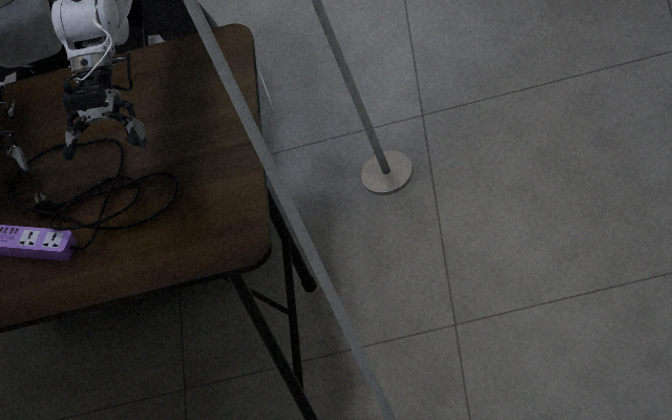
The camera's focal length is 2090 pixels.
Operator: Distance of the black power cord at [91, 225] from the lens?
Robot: 3.76 m
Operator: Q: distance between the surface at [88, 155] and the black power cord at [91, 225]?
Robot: 0.22 m
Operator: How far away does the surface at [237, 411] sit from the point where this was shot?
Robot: 4.40 m
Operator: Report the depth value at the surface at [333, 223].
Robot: 4.65 m
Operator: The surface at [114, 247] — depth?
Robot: 3.77 m
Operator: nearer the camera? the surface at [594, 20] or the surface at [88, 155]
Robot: the surface at [88, 155]
